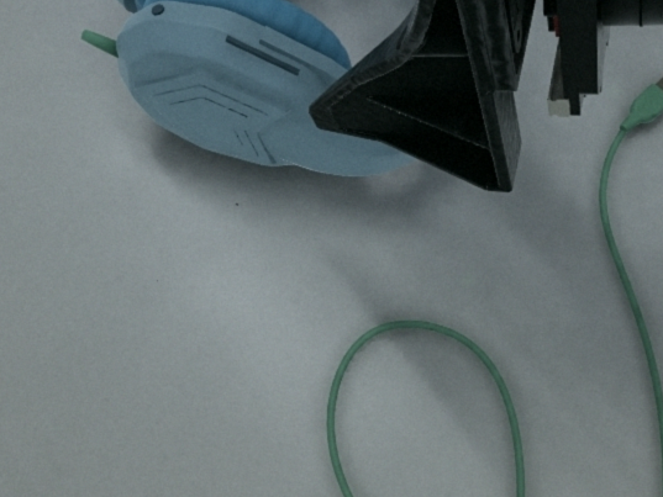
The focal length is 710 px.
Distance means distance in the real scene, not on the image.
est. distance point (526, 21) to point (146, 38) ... 17 centimetres
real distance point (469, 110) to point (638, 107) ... 20 centimetres
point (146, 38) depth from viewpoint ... 30 centimetres
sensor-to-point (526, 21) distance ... 20 centimetres
